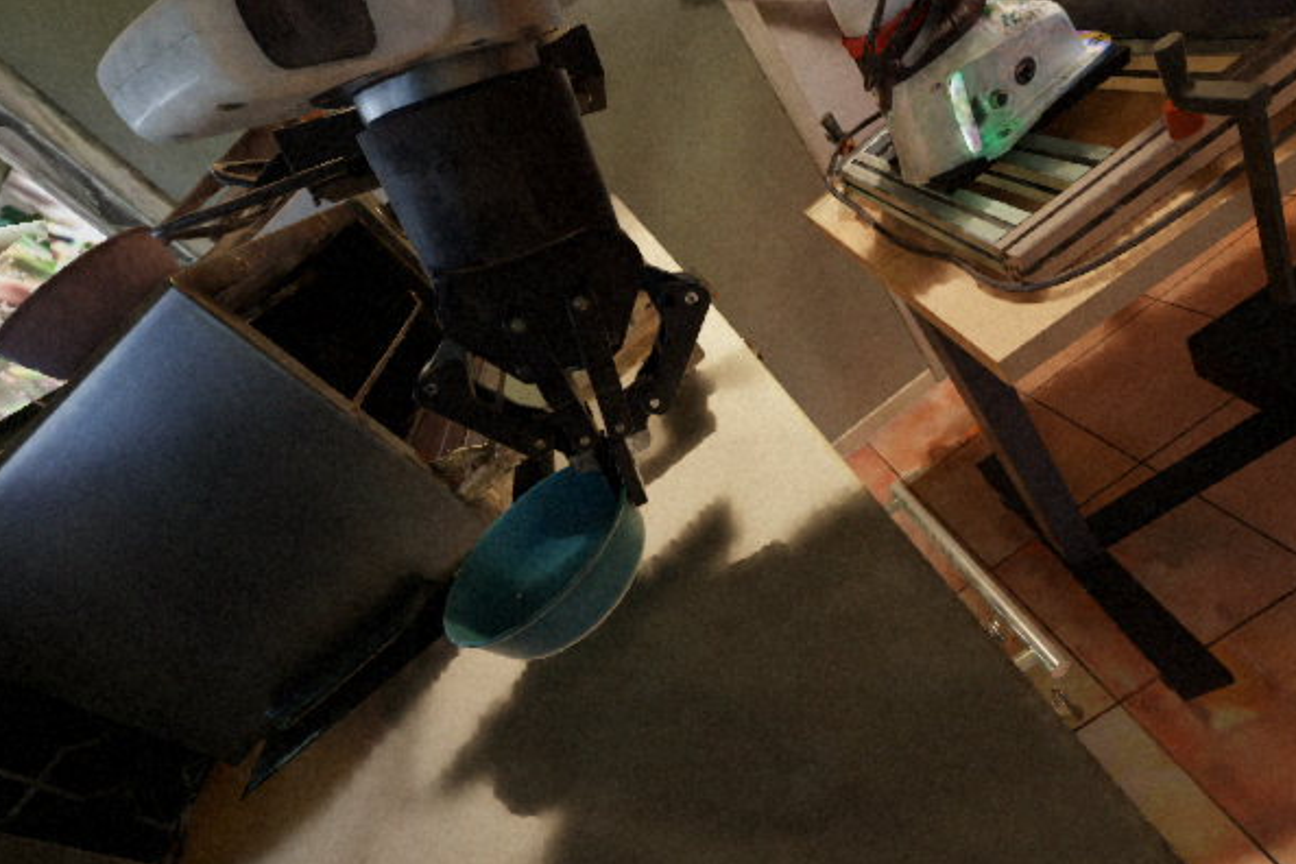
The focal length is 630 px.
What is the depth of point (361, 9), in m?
0.159
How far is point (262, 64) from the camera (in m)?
0.146
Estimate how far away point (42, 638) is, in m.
0.405
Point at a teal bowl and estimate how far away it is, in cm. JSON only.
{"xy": [577, 531], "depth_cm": 36.8}
